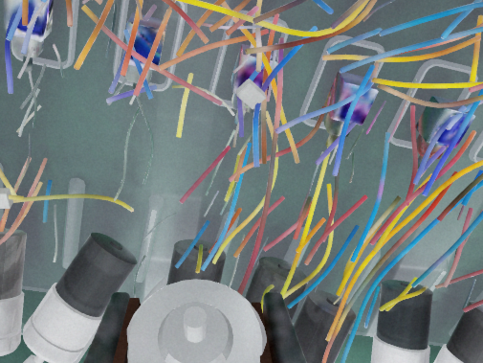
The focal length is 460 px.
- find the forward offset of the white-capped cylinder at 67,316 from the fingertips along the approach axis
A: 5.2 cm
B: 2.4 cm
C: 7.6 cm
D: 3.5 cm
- C: 7.6 cm
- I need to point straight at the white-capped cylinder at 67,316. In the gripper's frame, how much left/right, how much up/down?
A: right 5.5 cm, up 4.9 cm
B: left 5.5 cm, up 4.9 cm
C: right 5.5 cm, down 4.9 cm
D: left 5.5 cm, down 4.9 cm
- D: left 5.5 cm, down 4.9 cm
